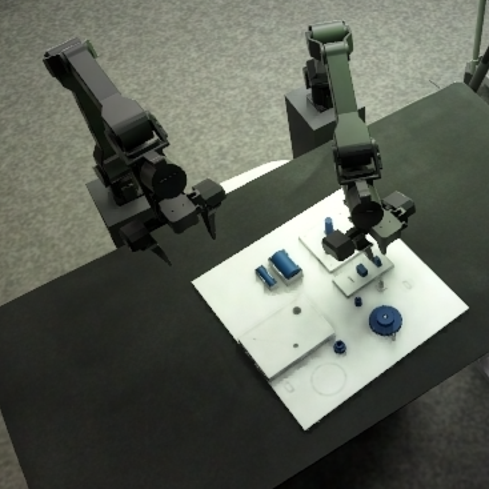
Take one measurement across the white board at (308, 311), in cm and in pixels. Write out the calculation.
Actual span ≈ 38.4 cm
Endpoints: (248, 357), (402, 241)
Span in the image = √((402 − 248)² + (357 − 241)²) = 193 px
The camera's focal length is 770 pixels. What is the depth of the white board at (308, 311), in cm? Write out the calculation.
Depth = focal length × actual span / span in the image = 770 × 38.4 / 193 = 153.2 cm
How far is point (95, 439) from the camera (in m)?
1.33
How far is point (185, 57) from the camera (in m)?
3.20
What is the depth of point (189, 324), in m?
1.46
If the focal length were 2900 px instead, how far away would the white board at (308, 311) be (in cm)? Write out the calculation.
Depth = focal length × actual span / span in the image = 2900 × 38.4 / 193 = 577.0 cm
